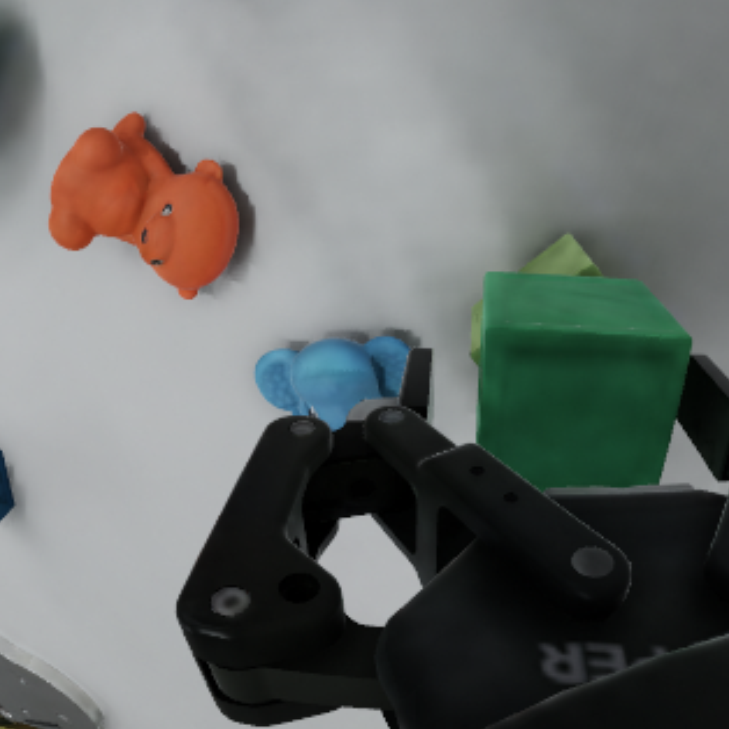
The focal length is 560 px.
In three-dimensional space, how far apart are the orange toy at (172, 210) and the spot at (723, 240)? Write numbers in words.
two hundred thirty-seven millimetres

How far does the camera sit from the orange toy at (172, 210)? Write numbers in words.
two hundred fifteen millimetres

Which is nearest the camera out of the spot at (344, 504) and the spot at (175, 586)?
the spot at (344, 504)

Guess how far the spot at (133, 514) is from the lens. Write numbers in words.
three hundred forty-three millimetres

What's the distance to the spot at (528, 614) from the camera position? Write numbers in words.
seventy millimetres

